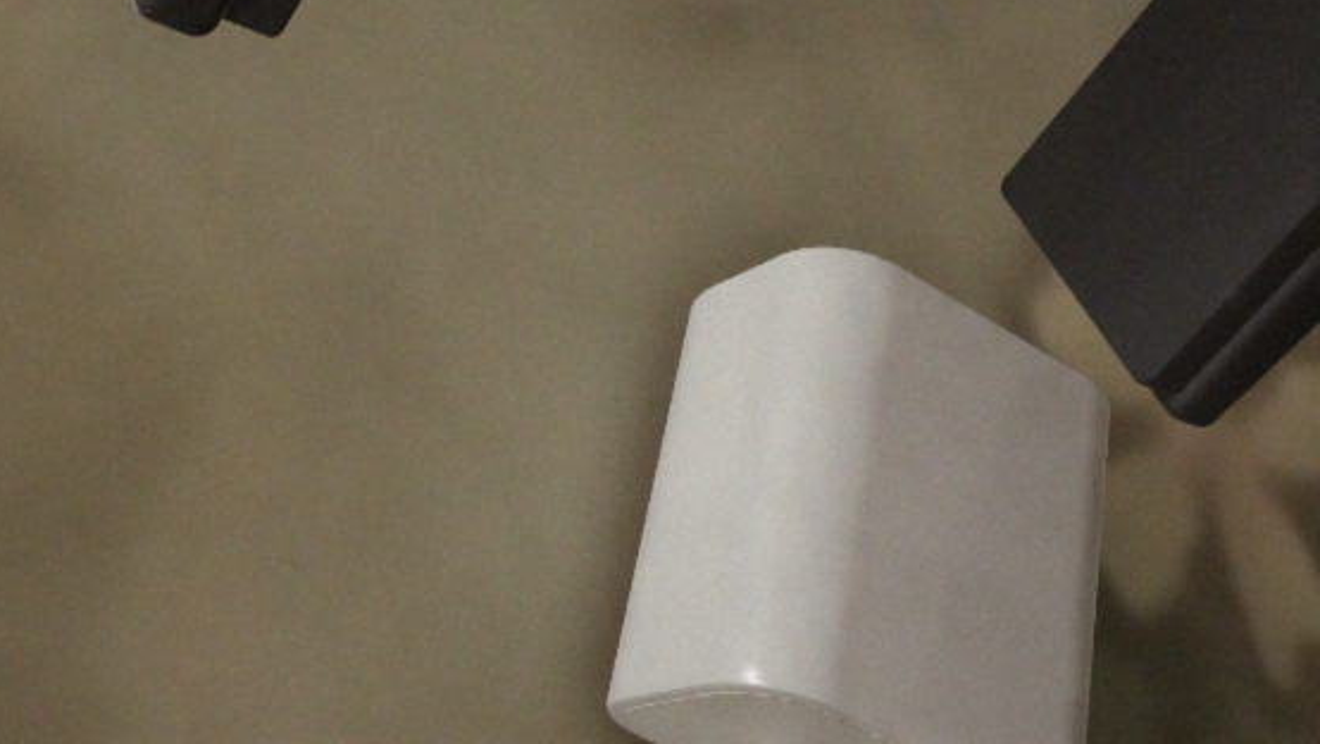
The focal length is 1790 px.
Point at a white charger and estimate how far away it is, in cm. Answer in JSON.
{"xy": [887, 461], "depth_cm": 15.9}
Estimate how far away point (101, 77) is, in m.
0.158
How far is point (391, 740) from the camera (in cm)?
15.4
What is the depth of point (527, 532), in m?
0.168
